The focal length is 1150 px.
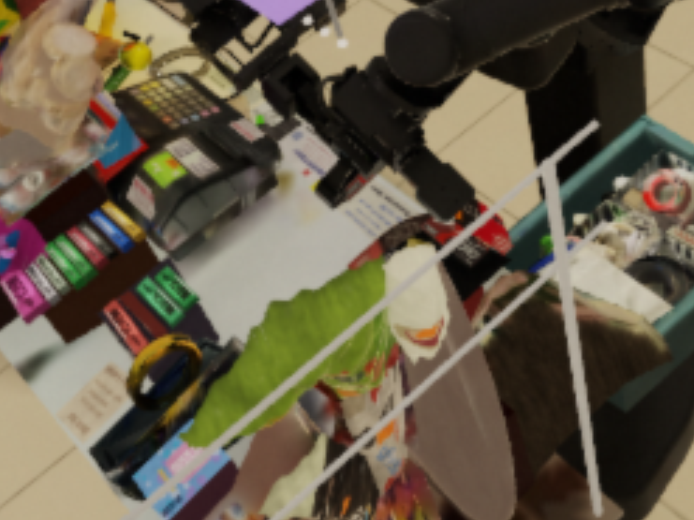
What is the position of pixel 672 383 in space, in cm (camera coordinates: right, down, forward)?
(64.7, 24.8, 226.0)

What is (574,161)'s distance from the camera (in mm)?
1938

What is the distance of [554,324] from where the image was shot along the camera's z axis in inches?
52.74

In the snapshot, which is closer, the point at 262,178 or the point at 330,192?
the point at 330,192

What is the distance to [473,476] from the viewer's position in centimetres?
109.6

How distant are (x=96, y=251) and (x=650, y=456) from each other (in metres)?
1.158

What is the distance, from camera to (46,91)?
154.9 centimetres

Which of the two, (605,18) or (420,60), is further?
(605,18)

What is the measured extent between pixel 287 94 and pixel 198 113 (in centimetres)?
34.5

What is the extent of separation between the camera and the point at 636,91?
1.886m

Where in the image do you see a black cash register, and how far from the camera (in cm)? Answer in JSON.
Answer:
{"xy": [200, 153], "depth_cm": 161.3}

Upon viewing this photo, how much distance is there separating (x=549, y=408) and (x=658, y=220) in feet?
1.350

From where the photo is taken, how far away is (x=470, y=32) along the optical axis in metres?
1.060

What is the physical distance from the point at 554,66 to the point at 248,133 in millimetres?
445

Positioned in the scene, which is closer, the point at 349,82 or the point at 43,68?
the point at 349,82

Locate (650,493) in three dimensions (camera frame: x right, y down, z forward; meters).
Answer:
(0.579, 0.448, 2.190)

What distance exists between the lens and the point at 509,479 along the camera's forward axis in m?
1.123

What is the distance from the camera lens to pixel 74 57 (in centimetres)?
152.9
